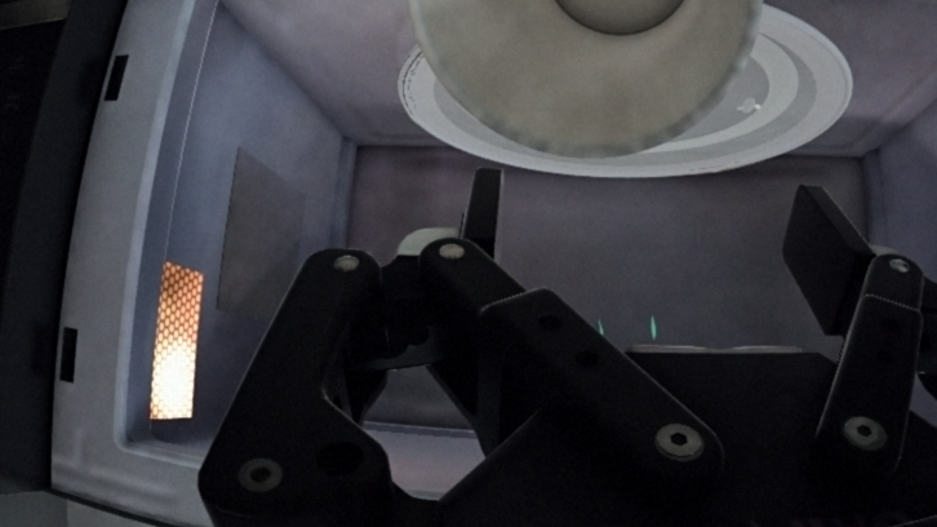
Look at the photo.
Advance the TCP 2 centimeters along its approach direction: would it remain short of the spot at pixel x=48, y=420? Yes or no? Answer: no
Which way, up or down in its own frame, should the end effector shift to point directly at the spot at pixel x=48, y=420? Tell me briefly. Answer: Move the gripper down.
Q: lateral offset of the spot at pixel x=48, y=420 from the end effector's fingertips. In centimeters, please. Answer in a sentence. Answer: Measured sideways from the fingers, the position of the spot at pixel x=48, y=420 is 25 centimeters left.
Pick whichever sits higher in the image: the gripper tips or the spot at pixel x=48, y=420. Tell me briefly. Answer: In the image, the gripper tips appear higher than the spot at pixel x=48, y=420.
